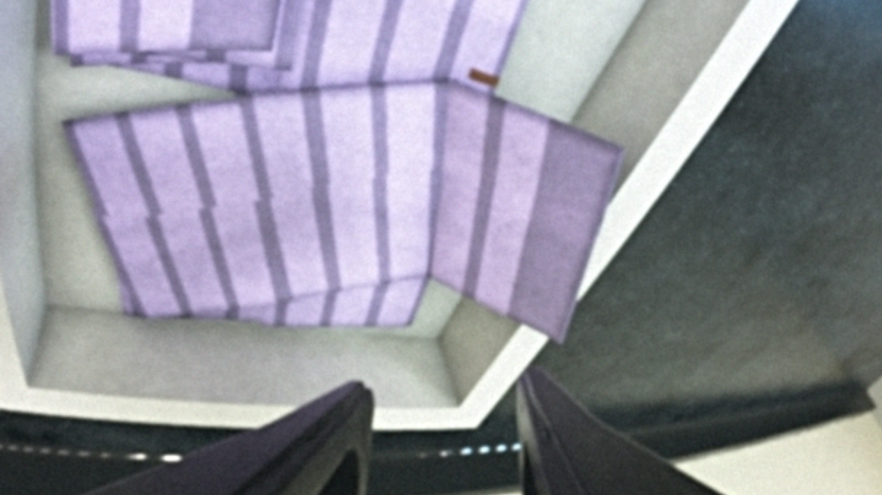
- tool tip to the spot at pixel (157,411) along axis: 97mm
- the spot at pixel (701,7) camera distance: 193mm
- end effector lateral offset to the spot at pixel (701,7): 94mm right
- required lateral move for the spot at pixel (157,411): left
